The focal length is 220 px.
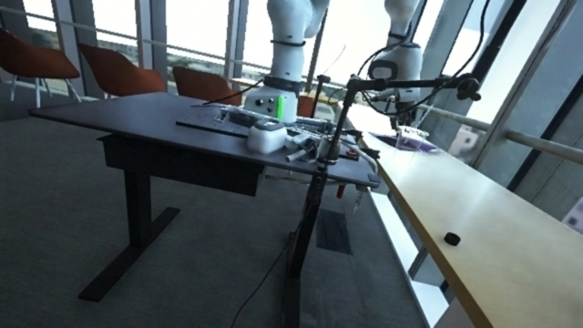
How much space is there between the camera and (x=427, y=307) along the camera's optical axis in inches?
43.70

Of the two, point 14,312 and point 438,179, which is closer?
point 438,179

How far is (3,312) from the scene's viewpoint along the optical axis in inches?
30.51

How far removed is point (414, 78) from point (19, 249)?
5.916ft

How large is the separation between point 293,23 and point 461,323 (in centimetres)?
75.0

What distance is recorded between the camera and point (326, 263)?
1.267 m

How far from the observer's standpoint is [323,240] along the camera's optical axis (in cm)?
144.1

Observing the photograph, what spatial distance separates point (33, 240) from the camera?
3.416 ft

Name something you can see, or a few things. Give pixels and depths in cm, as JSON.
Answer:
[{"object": "purple file holder", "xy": [391, 141], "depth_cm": 109.7}, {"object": "white rounded block", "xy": [263, 136], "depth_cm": 58.3}]

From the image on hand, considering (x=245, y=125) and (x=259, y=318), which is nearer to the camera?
(x=245, y=125)

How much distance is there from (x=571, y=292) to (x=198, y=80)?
231.2 centimetres

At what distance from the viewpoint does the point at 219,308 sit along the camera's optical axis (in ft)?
3.050

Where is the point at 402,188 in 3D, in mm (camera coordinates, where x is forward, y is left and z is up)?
(598, -299, -65)

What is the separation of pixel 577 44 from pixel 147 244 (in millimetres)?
1929

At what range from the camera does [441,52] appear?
168.5 centimetres

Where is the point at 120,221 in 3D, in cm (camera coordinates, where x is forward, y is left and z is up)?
(124.5, 96.0, -32.5)

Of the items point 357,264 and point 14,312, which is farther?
point 357,264

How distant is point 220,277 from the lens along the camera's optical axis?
105.9cm
